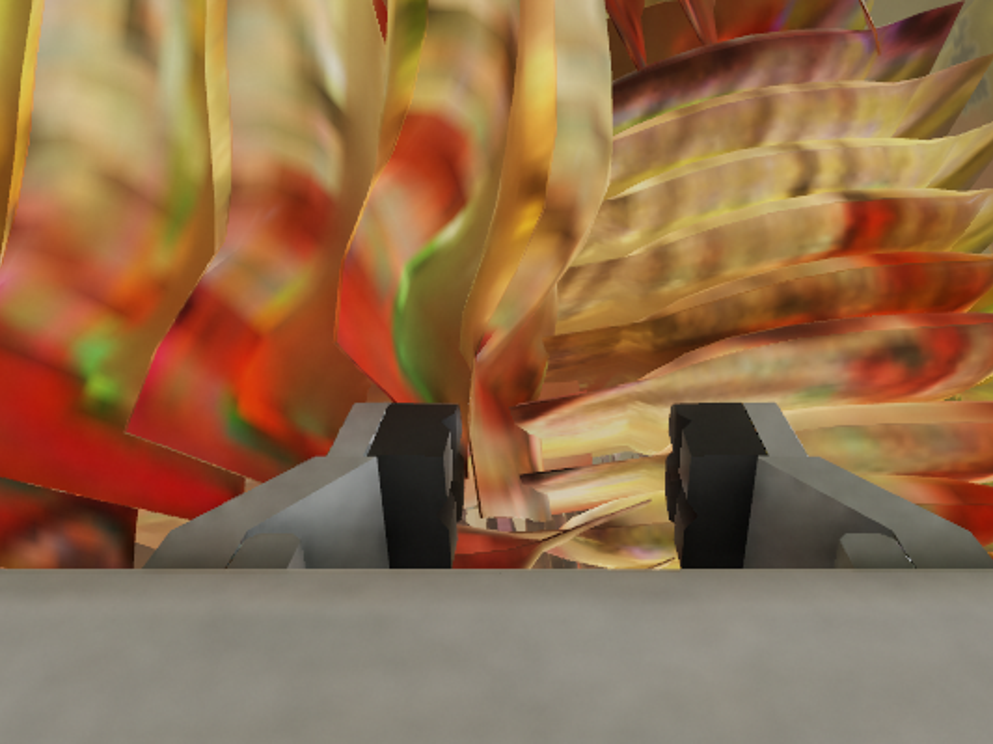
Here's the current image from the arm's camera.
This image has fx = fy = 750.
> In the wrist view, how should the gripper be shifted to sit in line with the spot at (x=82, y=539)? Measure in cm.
Left: 8.7 cm, then down: 2.9 cm
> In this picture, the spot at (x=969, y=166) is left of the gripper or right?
Right
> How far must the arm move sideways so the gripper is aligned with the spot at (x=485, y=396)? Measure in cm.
Left: 1.5 cm
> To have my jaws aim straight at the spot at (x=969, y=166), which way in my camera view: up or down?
Up
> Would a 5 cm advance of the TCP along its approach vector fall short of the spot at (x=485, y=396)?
Nope
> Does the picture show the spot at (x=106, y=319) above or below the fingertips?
Above
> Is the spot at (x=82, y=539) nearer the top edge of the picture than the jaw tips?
Nope
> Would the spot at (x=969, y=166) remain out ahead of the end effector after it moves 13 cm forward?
Nope
